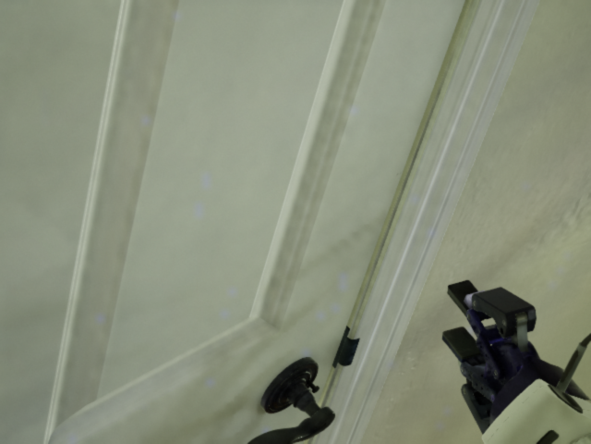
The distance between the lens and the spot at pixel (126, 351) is 1.28 m.
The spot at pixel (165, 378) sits 1.37 m from the camera.
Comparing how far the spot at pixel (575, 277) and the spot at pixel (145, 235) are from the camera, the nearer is the spot at pixel (145, 235).
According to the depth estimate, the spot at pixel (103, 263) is 1.18 m from the camera.
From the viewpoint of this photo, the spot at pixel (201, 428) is 1.47 m away.
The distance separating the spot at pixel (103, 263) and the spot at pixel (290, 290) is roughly 0.27 m.
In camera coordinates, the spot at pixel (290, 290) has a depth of 1.41 m.
